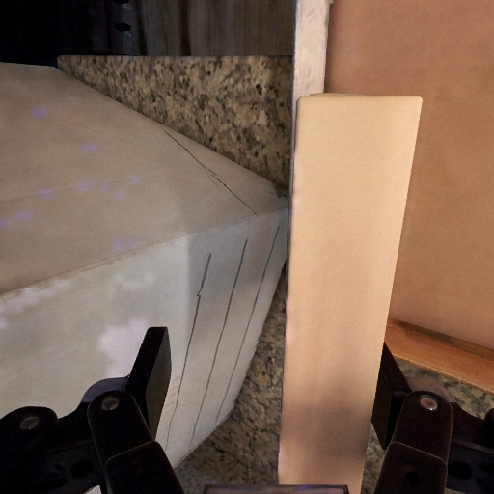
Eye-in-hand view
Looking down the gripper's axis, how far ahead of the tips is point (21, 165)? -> 125 mm
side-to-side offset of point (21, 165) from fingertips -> 152 mm to the left
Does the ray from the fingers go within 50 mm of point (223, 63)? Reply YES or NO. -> NO
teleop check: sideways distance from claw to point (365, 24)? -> 75 mm to the right
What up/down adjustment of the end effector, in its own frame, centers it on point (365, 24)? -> 137 mm up
